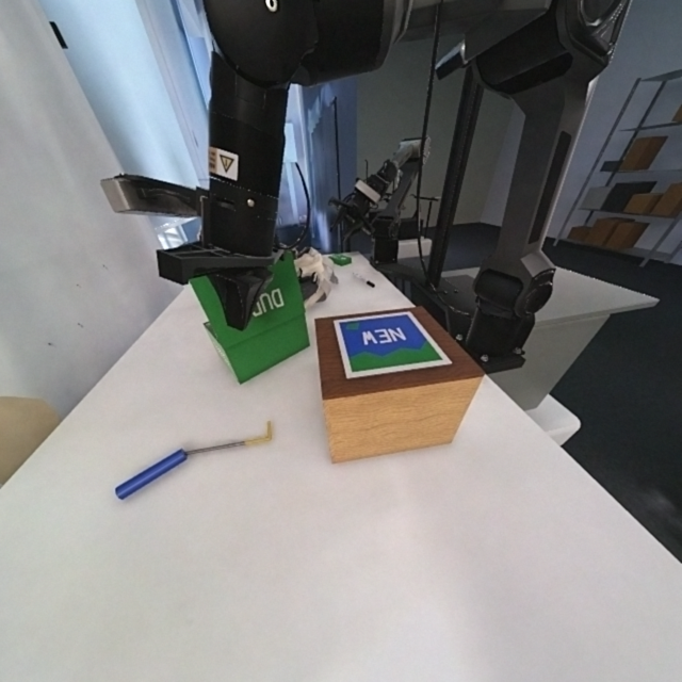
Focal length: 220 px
- the spot at (258, 467) observed depth: 29.7 cm
- shallower of the spot at (571, 445) and the flat rectangular panel seen at (356, 340): The flat rectangular panel seen at (356, 340)
- distance camera to the spot at (130, 130): 121.2 cm
- the spot at (595, 312) distance to camera: 60.5 cm
- distance the spot at (638, 582) to the flat rectangular panel seen at (356, 340): 34.5 cm
- the spot at (638, 582) camera range: 20.1 cm
- farther item, the spot at (362, 383) vs the spot at (558, 368): The spot at (558, 368)
